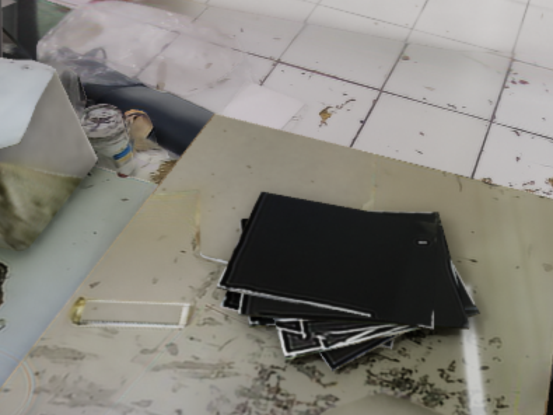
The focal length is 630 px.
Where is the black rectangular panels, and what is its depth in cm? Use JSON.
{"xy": [297, 240], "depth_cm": 38.3}
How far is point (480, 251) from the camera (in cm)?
40.6
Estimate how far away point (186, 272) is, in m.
0.375
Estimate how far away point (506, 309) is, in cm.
37.8
